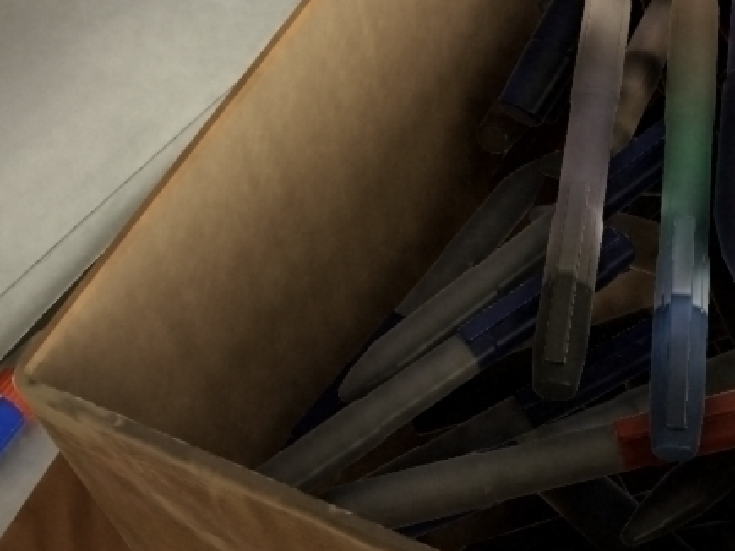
Measured from the camera, the glue stick @ (4, 408) is 68 cm away.
From the look of it, the point at (423, 129) is 24 cm from the camera.
How much farther the point at (53, 266) is than the point at (360, 281) from the camera: 45 cm.
